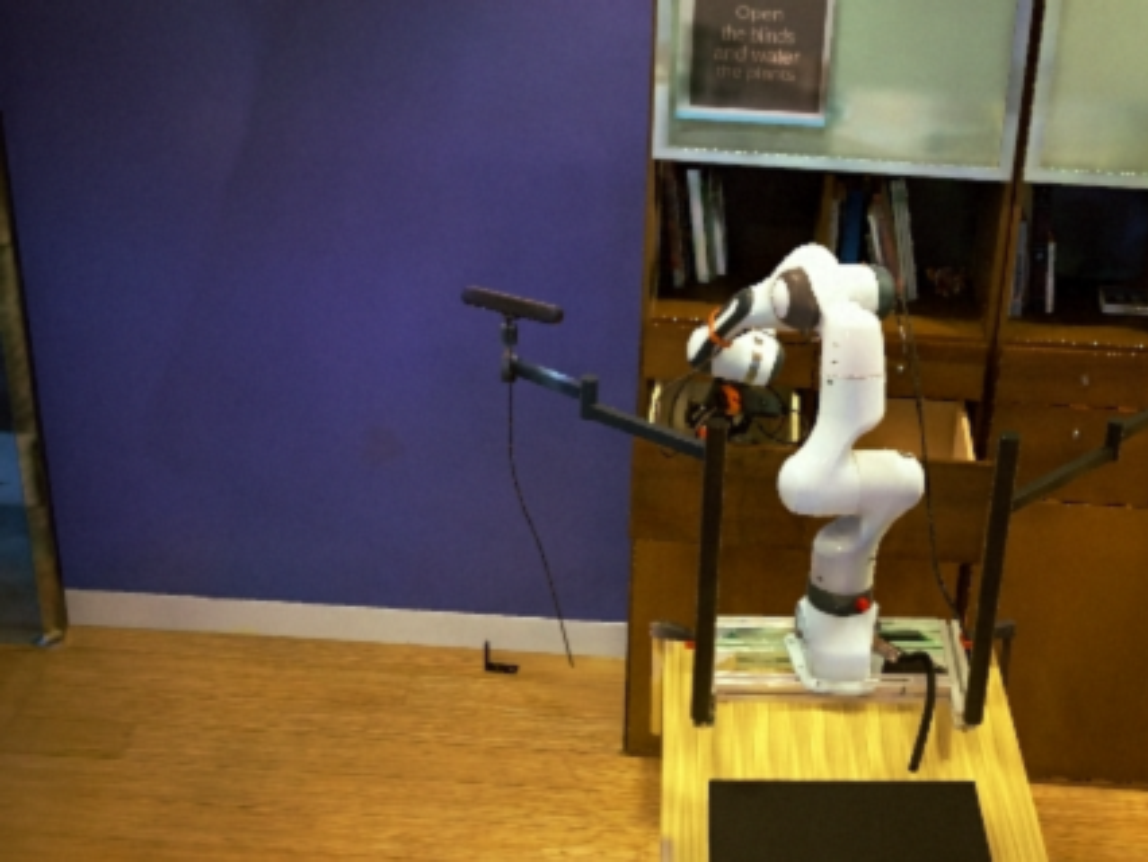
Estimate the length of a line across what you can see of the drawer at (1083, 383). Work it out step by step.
True span ~ 12.0 cm
Opposite edges: (1082, 406), (1086, 350)
Span in pixels = sqrt((1086 - 1082)**2 + (406 - 350)**2) = 56 px
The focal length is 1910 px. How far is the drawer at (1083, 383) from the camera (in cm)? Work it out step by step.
Depth = focal length * true span / span in pixels = 1910 * 12.0 / 56 = 409.3 cm
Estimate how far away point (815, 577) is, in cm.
336.7
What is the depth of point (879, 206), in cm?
397.3
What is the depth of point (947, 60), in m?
3.622
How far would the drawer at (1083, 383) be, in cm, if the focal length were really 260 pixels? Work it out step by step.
Depth = focal length * true span / span in pixels = 260 * 12.0 / 56 = 55.7 cm
